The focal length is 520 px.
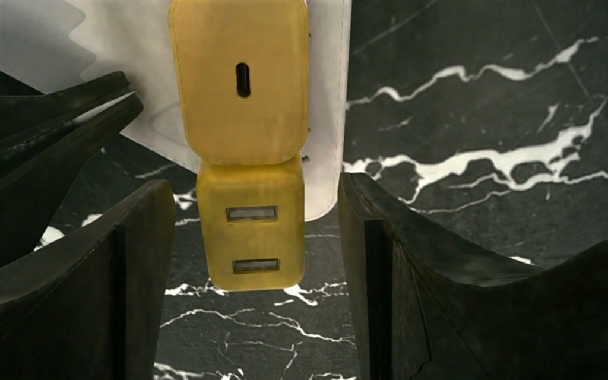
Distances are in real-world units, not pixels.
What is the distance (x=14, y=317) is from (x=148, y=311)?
0.179 feet

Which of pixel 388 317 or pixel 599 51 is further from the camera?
pixel 599 51

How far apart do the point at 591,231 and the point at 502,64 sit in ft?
0.28

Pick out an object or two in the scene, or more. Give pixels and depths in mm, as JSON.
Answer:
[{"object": "yellow-orange plug", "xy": [262, 58], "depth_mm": 106}]

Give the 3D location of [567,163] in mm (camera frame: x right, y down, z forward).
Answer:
(98, -10, 192)

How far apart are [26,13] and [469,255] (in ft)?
0.43

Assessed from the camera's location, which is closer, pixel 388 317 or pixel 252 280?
pixel 388 317

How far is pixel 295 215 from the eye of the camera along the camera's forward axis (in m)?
0.13

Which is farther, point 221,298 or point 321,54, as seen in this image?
point 221,298

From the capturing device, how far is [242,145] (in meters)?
0.12

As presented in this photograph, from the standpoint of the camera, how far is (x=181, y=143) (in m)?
0.17

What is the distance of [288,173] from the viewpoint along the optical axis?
122 mm

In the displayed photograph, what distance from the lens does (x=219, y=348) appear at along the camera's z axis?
30.2cm

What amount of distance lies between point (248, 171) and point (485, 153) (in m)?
0.11

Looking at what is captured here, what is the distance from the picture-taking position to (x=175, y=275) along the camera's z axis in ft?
0.88

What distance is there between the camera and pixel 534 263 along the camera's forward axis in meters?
0.22

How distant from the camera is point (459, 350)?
67mm

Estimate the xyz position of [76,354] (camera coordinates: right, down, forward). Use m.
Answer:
(-0.039, 0.028, 0.089)
